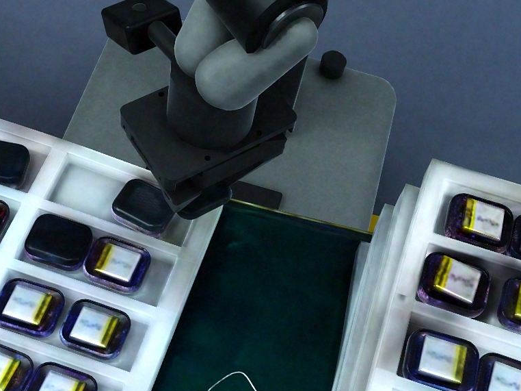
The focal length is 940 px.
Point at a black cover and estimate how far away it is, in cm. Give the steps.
Pixel: (62, 240)
Edges: (30, 231), (86, 248)
Size in the image = √((86 - 30)² + (248 - 231)²) = 59 px
Physical size ≈ 4.6 cm
Distance from the camera = focal length · physical size / size in the image = 940 · 4.6 / 59 = 73.3 cm
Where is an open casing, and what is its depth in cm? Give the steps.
Pixel: (33, 315)
Edges: (21, 333), (36, 282)
Size in the image = √((36 - 21)² + (333 - 282)²) = 53 px
Physical size ≈ 4.0 cm
Distance from the camera = focal length · physical size / size in the image = 940 · 4.0 / 53 = 70.9 cm
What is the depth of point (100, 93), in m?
1.411
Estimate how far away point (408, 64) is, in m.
1.796
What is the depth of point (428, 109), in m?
1.746
